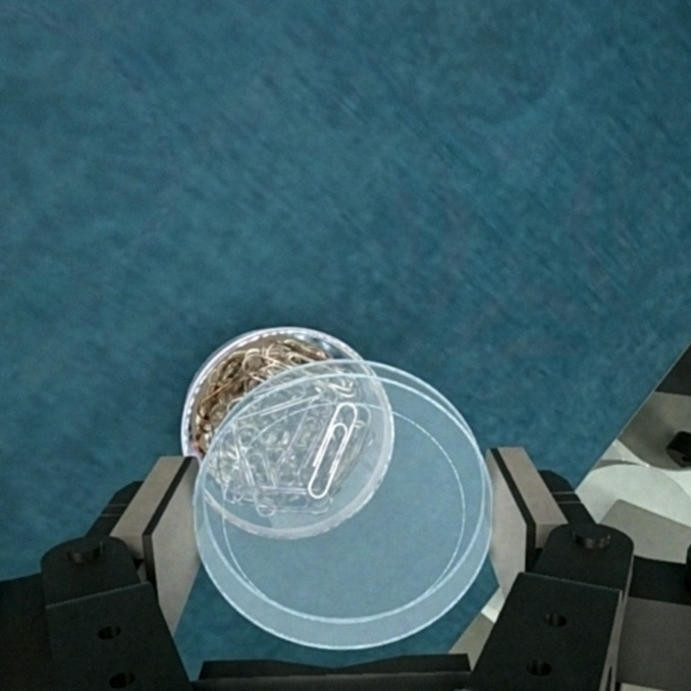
Input: Could a parallel gripper set to 100 millimetres close around the clear round lid?
Output: yes
